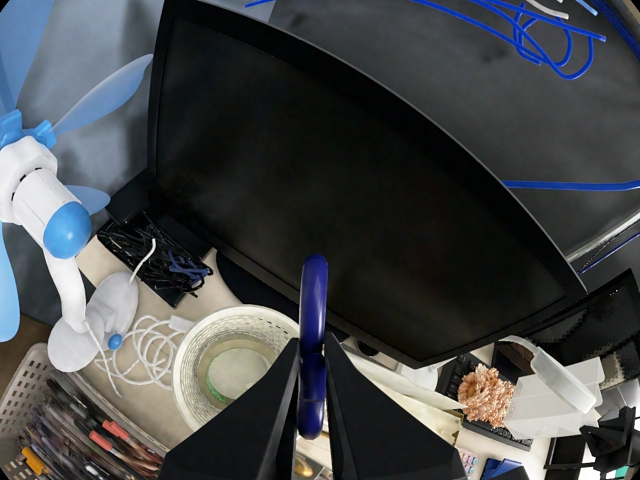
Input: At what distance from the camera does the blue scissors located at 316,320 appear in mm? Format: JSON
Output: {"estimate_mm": 94}
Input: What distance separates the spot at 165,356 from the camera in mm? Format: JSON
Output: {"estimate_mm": 302}
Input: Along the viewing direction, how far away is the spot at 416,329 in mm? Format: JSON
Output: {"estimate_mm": 290}
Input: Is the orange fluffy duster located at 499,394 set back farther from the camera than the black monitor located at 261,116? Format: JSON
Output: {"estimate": true}
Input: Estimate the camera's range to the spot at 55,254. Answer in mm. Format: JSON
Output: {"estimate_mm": 119}
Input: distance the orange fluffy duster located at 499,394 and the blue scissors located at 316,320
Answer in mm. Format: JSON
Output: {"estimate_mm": 512}
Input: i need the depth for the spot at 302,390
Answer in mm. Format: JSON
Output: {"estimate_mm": 83}
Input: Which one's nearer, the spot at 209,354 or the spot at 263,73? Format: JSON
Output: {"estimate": "spot at 263,73"}
